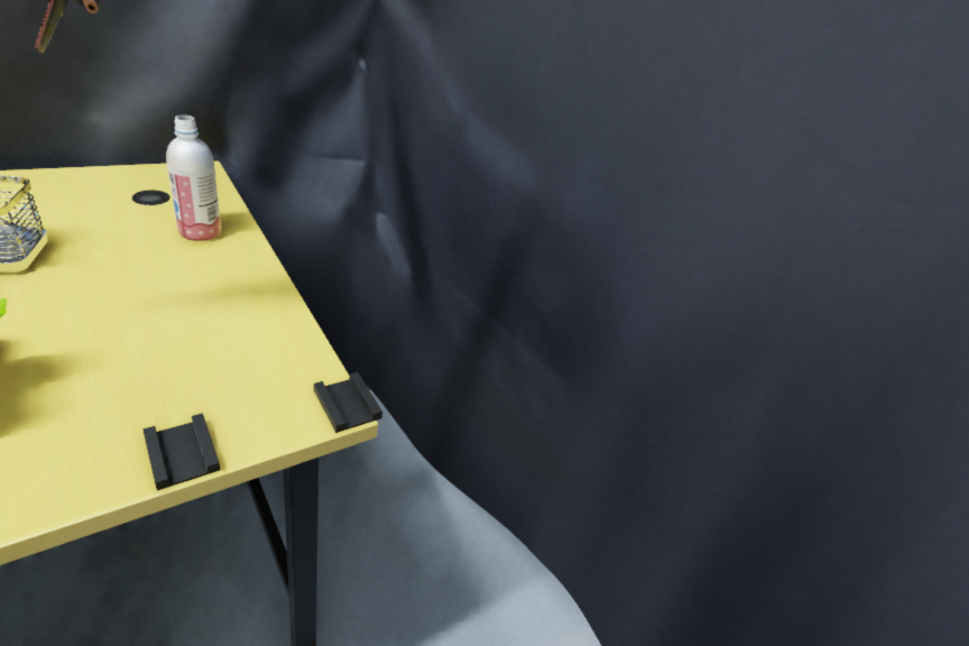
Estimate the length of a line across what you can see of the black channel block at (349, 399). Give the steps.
Physical span ~ 6.0 cm
Endpoints: (325, 412), (369, 390)
Span in the image = sqrt((369 - 325)**2 + (412 - 390)**2) = 49 px
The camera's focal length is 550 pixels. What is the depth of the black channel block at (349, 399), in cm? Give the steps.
Distance from the camera = focal length * physical span / span in the image = 550 * 6.0 / 49 = 67.3 cm
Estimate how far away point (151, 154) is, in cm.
109.5
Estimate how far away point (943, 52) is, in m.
0.478
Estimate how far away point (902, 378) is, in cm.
53.9
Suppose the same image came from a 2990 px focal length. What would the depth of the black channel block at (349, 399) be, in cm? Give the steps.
Distance from the camera = focal length * physical span / span in the image = 2990 * 6.0 / 49 = 366.1 cm
